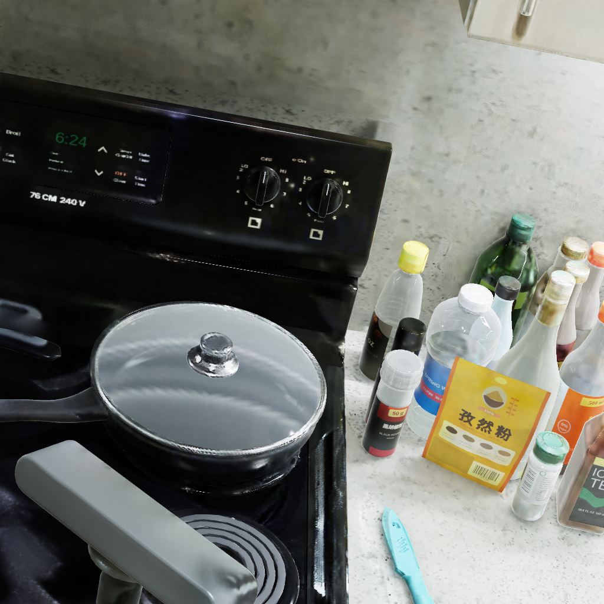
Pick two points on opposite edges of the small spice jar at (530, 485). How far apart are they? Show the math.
True size ≈ 4.0 cm
Edge pixels: (519, 481), (550, 494)
Size in the image = √((550 − 519)² + (494 − 481)²) = 34 px
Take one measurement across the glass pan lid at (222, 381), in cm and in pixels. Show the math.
True size ≈ 27.0 cm
Edge pixels: (90, 355), (325, 402)
Size in the image = √((325 − 90)² + (402 − 355)²) = 240 px
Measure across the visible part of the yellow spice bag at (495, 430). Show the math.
True size ≈ 11.6 cm
Edge pixels: (438, 407), (529, 444)
Size in the image = √((529 − 438)² + (444 − 407)²) = 98 px
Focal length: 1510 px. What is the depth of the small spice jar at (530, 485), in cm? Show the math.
Depth = focal length × true size / size in the image = 1510 × 4.0 / 34 = 177.6 cm
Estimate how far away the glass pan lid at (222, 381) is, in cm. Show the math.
Depth = focal length × true size / size in the image = 1510 × 27.0 / 240 = 169.9 cm
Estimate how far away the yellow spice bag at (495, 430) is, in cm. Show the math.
Depth = focal length × true size / size in the image = 1510 × 11.6 / 98 = 178.7 cm
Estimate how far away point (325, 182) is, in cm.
178.5
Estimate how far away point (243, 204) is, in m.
1.805
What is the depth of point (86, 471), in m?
0.960
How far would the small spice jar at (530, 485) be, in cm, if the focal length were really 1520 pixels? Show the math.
Depth = focal length × true size / size in the image = 1520 × 4.0 / 34 = 178.8 cm
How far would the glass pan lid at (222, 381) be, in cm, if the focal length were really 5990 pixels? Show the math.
Depth = focal length × true size / size in the image = 5990 × 27.0 / 240 = 673.9 cm
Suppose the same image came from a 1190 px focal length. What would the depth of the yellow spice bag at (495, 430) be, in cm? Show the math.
Depth = focal length × true size / size in the image = 1190 × 11.6 / 98 = 140.9 cm
